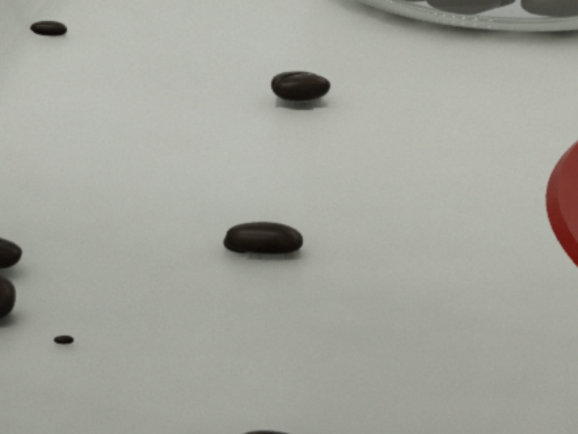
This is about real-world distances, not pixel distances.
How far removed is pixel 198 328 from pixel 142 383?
25 millimetres

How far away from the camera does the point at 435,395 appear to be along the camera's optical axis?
0.54 m

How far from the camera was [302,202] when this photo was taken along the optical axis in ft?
2.03

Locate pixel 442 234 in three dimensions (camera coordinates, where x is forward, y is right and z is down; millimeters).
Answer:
(609, 23, 3)

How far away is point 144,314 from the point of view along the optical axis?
56.4cm

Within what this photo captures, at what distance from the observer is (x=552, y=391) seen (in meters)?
0.55

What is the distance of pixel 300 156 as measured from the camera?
643 millimetres

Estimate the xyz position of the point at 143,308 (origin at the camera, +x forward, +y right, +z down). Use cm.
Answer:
(56.6, -2.0, 1.3)

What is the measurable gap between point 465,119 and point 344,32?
0.06 m

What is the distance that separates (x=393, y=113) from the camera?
0.67m

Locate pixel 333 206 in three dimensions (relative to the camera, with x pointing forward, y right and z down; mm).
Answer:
(618, 7, -2)

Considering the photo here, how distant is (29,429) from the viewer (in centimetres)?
51.8

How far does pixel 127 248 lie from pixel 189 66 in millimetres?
103

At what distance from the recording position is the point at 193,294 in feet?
1.88

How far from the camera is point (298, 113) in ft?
2.19

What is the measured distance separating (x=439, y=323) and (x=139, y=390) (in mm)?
54

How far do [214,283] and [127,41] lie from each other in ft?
0.43
